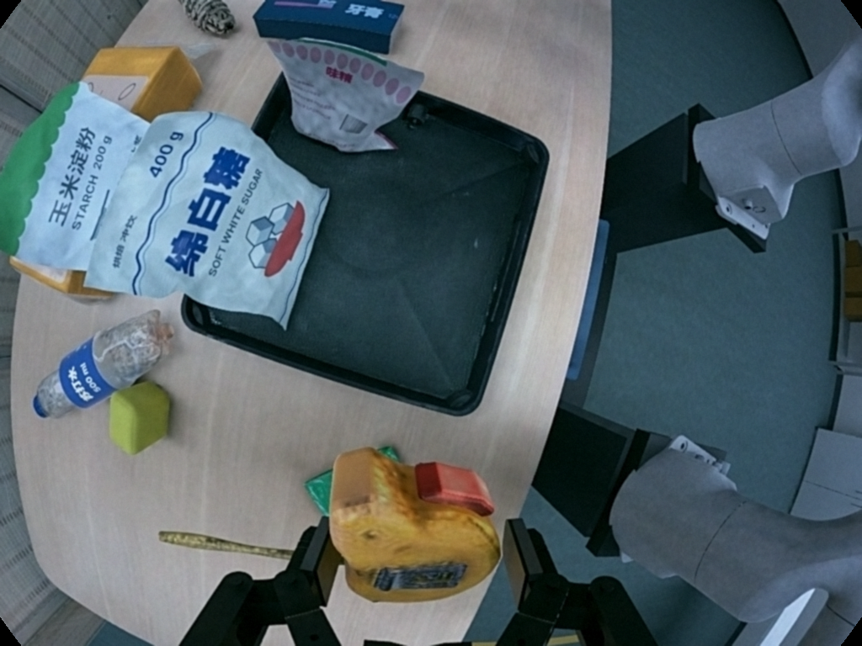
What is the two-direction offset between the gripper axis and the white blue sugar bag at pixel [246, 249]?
Left: 125 mm and up: 133 mm
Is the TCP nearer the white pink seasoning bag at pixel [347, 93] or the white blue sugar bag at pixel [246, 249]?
The white blue sugar bag
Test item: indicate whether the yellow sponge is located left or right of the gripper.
Left
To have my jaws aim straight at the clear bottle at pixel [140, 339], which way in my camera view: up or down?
Up
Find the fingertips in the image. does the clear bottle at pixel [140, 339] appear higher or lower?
Higher
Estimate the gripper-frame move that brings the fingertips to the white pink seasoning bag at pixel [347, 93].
Left: 60 mm, up: 256 mm and forward: 125 mm
